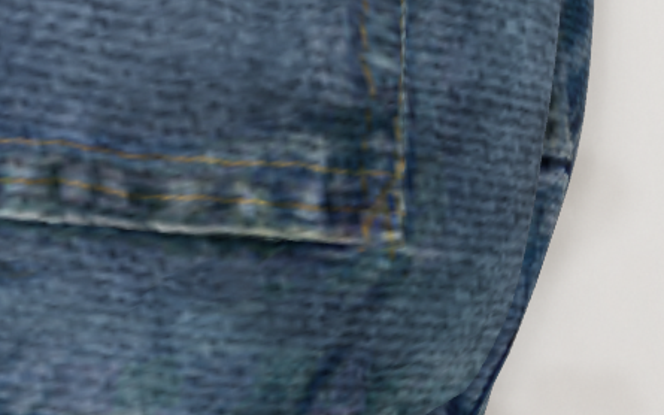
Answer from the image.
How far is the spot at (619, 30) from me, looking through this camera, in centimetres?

approx. 22.6 cm

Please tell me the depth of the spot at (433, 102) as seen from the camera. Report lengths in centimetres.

approx. 17.7 cm

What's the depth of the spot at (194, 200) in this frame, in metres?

approx. 0.164 m

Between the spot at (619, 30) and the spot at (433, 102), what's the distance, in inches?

approx. 2.7 in

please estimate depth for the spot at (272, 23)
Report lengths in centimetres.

approx. 16.7 cm

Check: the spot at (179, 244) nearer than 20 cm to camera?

yes

